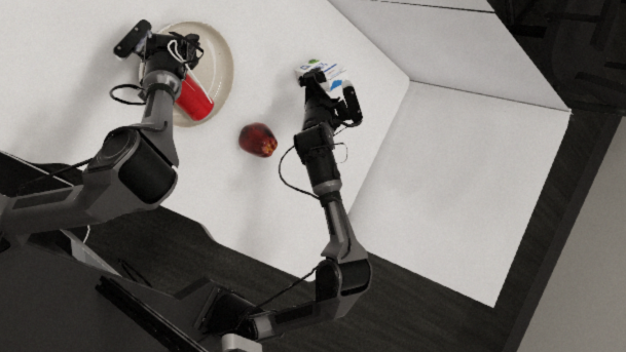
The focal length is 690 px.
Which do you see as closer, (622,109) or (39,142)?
(39,142)

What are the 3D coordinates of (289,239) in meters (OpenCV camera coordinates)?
(-0.057, 0.154, 1.666)

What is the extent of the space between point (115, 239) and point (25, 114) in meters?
1.092

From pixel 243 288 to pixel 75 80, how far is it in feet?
5.077

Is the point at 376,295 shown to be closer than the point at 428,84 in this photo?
No

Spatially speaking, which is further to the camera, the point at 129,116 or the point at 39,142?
the point at 129,116

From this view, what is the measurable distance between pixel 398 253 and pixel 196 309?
513mm

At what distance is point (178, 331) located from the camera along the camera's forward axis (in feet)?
3.787

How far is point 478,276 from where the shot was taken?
1.542 meters

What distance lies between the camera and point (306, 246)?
1713mm

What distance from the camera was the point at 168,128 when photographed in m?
0.949

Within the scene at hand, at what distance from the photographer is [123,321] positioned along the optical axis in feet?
4.530

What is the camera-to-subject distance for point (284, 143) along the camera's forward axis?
157.7 centimetres

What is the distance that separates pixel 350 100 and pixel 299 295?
1.628 m

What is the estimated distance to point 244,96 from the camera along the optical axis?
4.817 ft

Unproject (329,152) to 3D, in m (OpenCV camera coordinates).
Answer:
(0.031, -0.044, 1.281)

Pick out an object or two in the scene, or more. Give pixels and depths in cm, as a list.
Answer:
- dark red fruit (250, 140): 144.6 cm

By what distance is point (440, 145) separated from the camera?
1.716 meters
